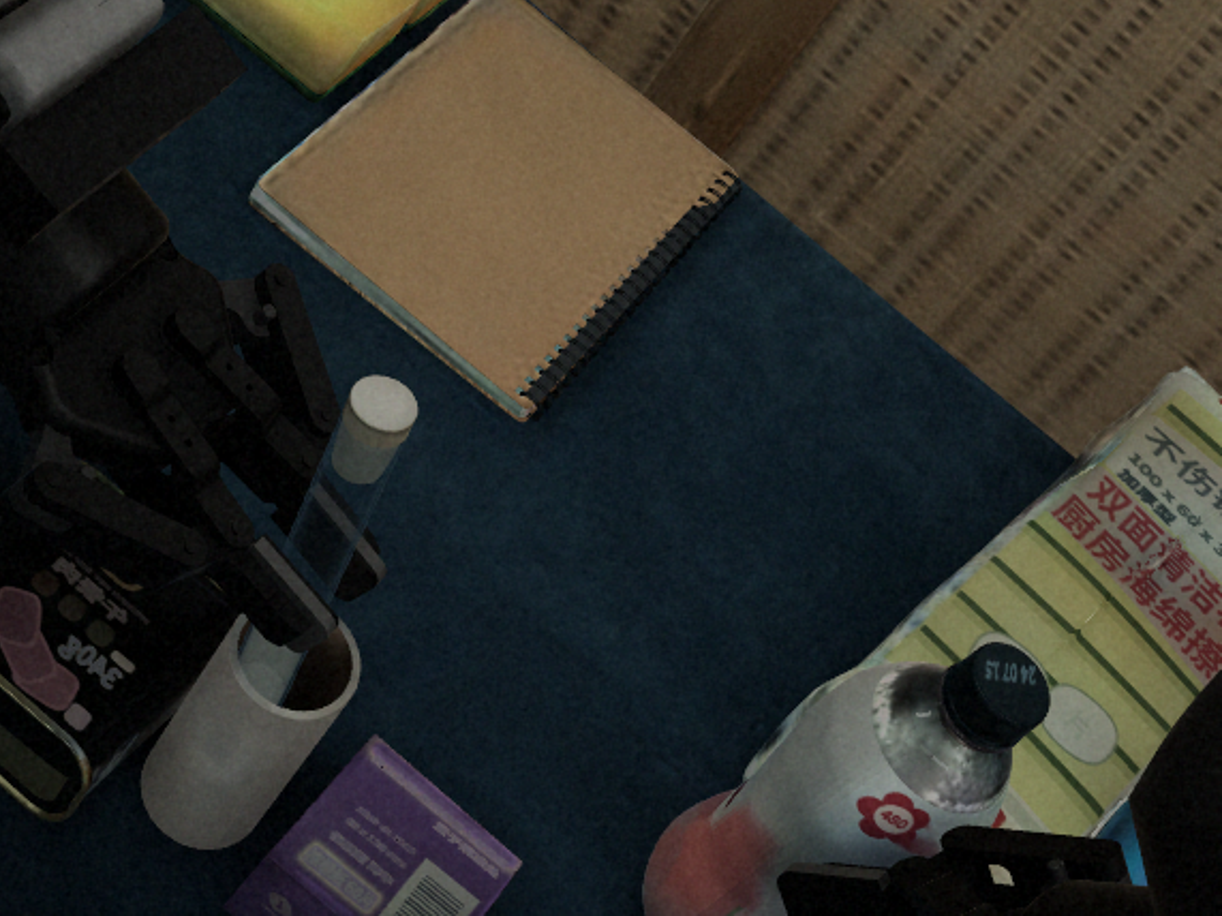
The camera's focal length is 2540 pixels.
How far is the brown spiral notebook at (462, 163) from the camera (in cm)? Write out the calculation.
Real span ~ 15.5 cm
Edges: (366, 85), (636, 305)
Span in the image = sqrt((636 - 366)**2 + (305 - 85)**2) = 348 px
Distance from the camera = focal length * real span / span in the image = 2540 * 15.5 / 348 = 113.1 cm
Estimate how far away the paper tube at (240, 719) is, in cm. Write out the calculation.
Real span ~ 4.4 cm
Edges: (193, 688), (303, 760)
Span in the image = sqrt((303 - 193)**2 + (760 - 688)**2) = 131 px
Distance from the camera = focal length * real span / span in the image = 2540 * 4.4 / 131 = 85.3 cm
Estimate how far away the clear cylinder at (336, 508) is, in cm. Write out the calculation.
Real span ~ 2.0 cm
Edges: (306, 495), (367, 522)
Span in the image = sqrt((367 - 306)**2 + (522 - 495)**2) = 67 px
Distance from the camera = focal length * real span / span in the image = 2540 * 2.0 / 67 = 75.8 cm
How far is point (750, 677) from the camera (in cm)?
104.0
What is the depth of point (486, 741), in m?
0.966
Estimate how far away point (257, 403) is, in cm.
79.4
